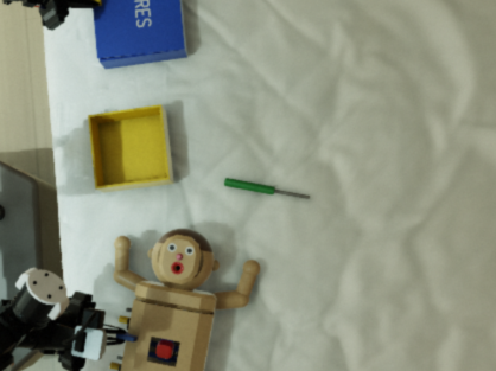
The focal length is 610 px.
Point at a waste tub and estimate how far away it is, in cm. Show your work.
Location: (141, 158)
Opposite edges: (126, 109), (134, 188)
Size in the image = sqrt((134 - 126)**2 + (188 - 109)**2) = 79 px
Real size ~ 13.5 cm
Depth = focal length * real size / size in the image = 610 * 13.5 / 79 = 104.2 cm
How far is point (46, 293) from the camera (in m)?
0.81
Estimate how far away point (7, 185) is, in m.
1.46
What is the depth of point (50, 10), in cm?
96.2
